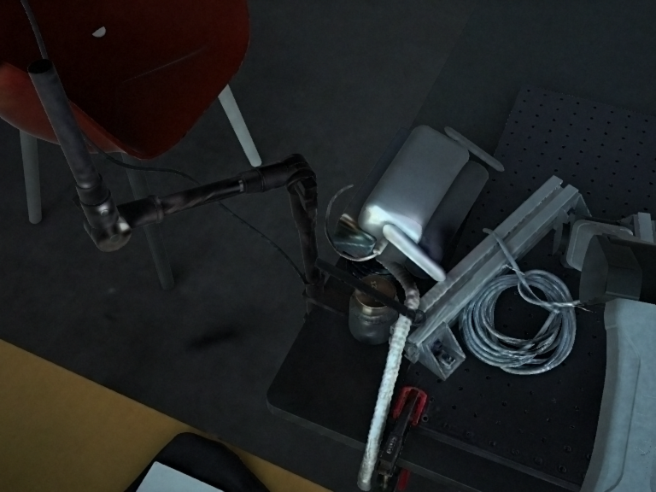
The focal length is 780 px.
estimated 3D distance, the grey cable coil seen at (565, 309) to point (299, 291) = 1.09 m
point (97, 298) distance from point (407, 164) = 1.20 m
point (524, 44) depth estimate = 1.30 m
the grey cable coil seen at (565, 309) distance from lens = 0.93 m
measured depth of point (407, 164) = 0.99 m
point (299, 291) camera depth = 1.96 m
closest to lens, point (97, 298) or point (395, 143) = point (395, 143)
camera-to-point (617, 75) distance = 1.25 m
